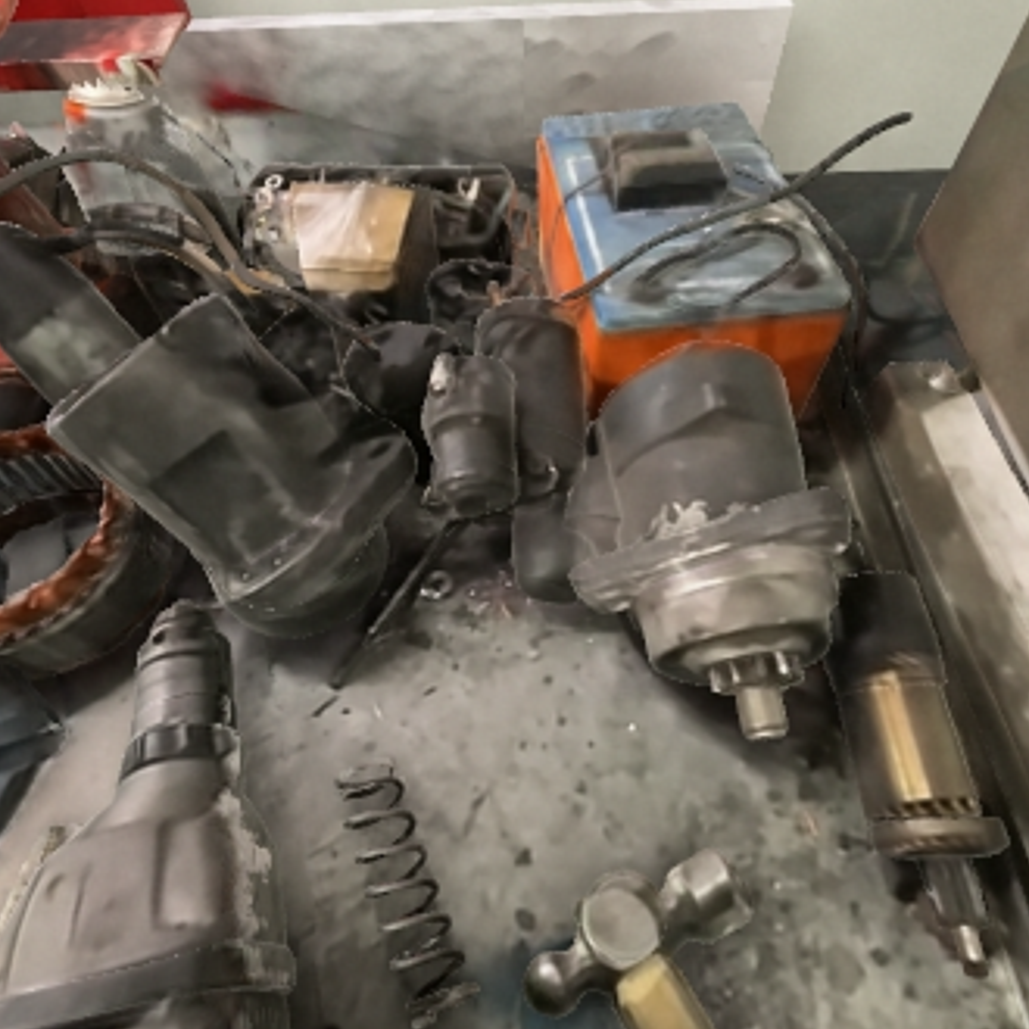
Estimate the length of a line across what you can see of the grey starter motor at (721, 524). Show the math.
Real size ≈ 13.4 cm
Endpoints: (586, 437), (838, 599)
Size in pixels = √((838 − 586)² + (599 − 437)²) = 300 px
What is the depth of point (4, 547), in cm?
37.0
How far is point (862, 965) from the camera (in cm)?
25.7
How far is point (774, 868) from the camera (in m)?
0.28
